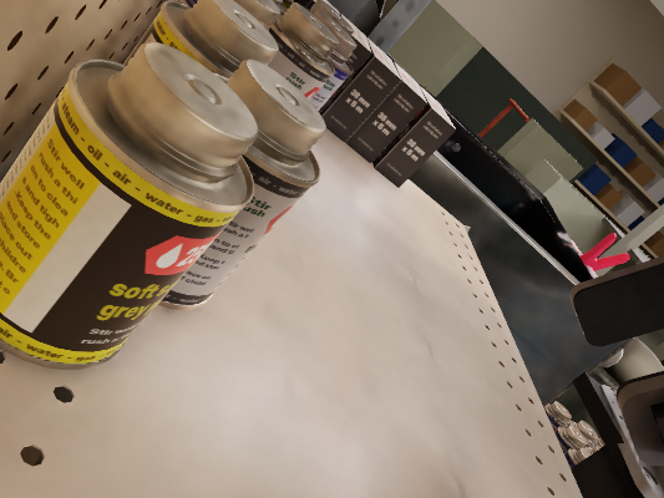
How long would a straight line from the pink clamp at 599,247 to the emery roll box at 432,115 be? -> 567 mm
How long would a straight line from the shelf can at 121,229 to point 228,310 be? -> 128 mm
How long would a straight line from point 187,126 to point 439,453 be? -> 244 mm
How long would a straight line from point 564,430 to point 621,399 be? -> 1167 mm
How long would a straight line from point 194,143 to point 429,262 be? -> 431 mm
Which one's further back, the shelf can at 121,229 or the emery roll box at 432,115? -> the emery roll box
